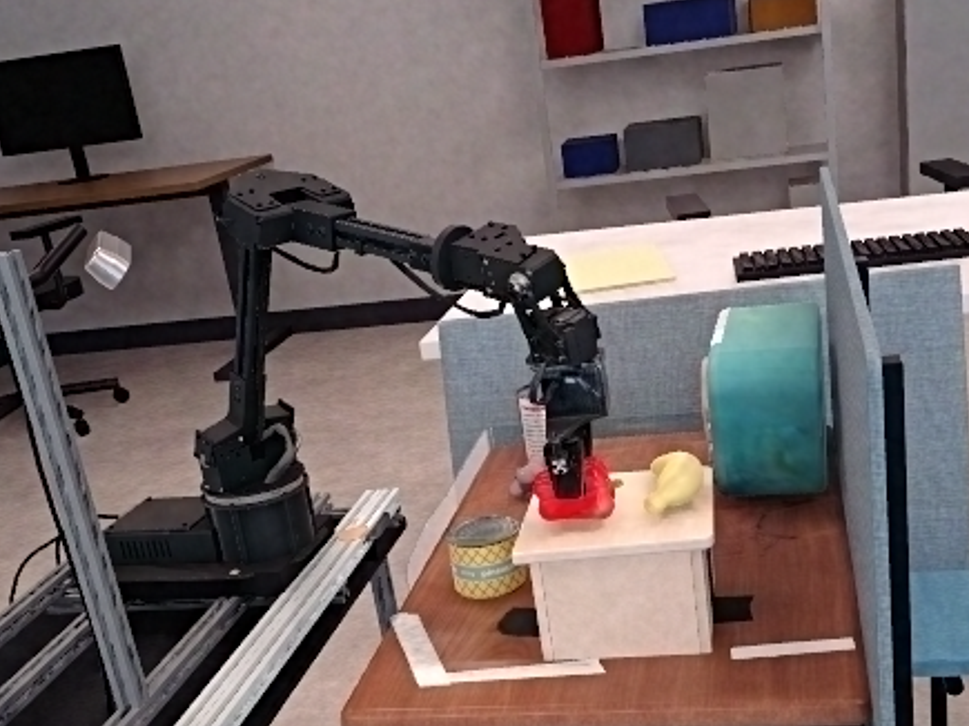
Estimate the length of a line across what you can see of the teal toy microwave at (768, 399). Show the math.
Physical size ≈ 12.4 cm
Edge pixels: (701, 402), (824, 397)
Size in the image = √((824 − 701)² + (402 − 397)²) = 123 px
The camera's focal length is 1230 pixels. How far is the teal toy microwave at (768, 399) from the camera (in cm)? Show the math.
Distance = focal length × physical size ÷ size in the image = 1230 × 12.4 ÷ 123 = 124.0 cm
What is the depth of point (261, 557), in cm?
116.8
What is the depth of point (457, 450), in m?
1.514
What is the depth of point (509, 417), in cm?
149.8
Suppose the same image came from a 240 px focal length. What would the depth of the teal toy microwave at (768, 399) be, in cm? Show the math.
Distance = focal length × physical size ÷ size in the image = 240 × 12.4 ÷ 123 = 24.2 cm
